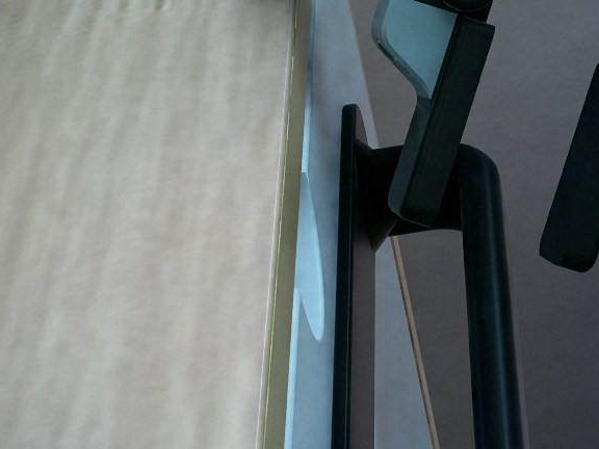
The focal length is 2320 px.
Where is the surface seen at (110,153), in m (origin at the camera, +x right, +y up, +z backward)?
(-0.033, 0.012, -0.400)

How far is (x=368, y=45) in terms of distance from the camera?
0.903m

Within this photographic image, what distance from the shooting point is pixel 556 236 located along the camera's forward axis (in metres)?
0.427

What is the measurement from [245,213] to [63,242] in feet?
0.099

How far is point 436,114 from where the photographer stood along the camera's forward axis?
412 millimetres

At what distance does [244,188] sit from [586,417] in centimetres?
30.4

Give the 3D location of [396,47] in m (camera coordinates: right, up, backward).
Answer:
(0.017, 0.032, -0.413)

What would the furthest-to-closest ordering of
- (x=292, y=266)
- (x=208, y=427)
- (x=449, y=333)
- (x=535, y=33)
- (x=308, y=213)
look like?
(x=535, y=33) → (x=449, y=333) → (x=308, y=213) → (x=292, y=266) → (x=208, y=427)

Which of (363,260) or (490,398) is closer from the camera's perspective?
(490,398)

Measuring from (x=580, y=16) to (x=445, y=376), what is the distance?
24.0cm

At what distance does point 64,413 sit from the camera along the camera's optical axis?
332mm

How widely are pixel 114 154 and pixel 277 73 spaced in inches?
1.38

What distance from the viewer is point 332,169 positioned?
1.486 ft

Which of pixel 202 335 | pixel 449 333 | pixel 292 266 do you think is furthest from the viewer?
pixel 449 333

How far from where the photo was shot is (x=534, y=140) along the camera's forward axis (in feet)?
2.659

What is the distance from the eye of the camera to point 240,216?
372 millimetres

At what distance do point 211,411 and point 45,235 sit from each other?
0.217ft

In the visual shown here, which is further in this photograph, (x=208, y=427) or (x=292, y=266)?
(x=292, y=266)

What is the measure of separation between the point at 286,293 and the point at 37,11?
0.121m

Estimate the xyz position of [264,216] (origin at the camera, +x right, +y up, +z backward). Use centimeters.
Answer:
(-0.6, 0.1, -37.0)

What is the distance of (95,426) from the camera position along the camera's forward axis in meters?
0.327

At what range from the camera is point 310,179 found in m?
0.414

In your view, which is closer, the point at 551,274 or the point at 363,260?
the point at 363,260
